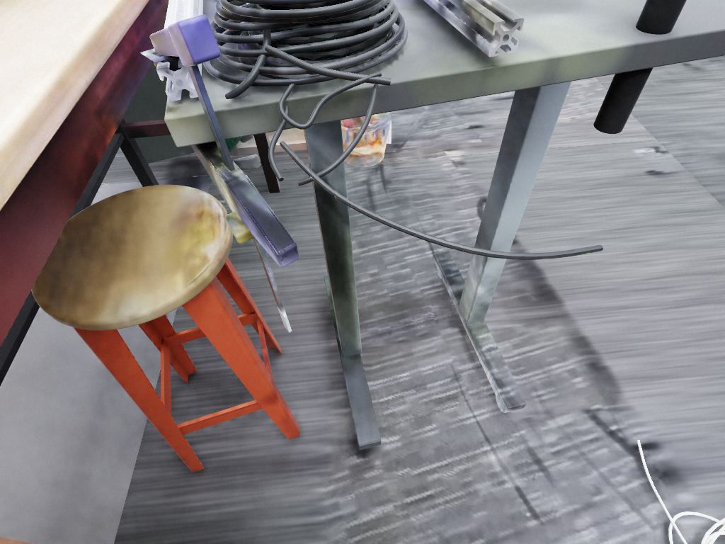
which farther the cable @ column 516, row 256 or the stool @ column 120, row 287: the stool
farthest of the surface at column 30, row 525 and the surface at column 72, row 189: the surface at column 30, row 525
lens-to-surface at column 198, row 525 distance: 1016 mm
